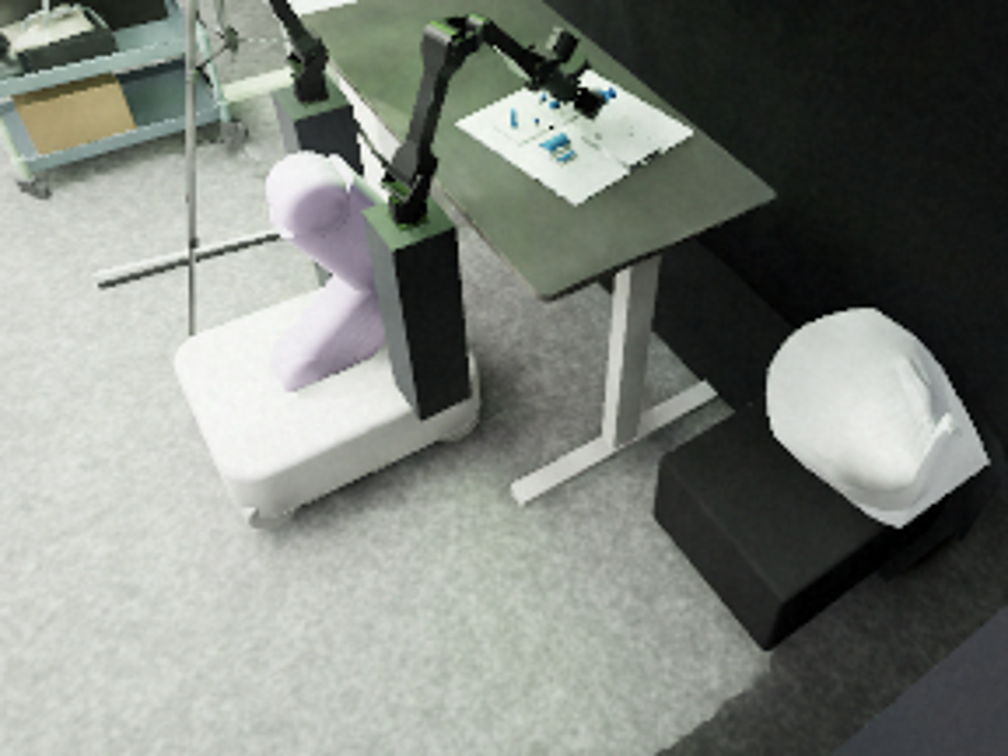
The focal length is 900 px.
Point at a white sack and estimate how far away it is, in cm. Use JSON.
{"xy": [852, 379], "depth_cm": 201.8}
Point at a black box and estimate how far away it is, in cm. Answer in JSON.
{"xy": [761, 498], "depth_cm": 202.7}
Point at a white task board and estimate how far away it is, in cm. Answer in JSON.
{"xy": [603, 162], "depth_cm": 197.1}
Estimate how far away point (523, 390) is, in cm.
253.8
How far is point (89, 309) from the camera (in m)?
2.630
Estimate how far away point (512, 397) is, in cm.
251.9
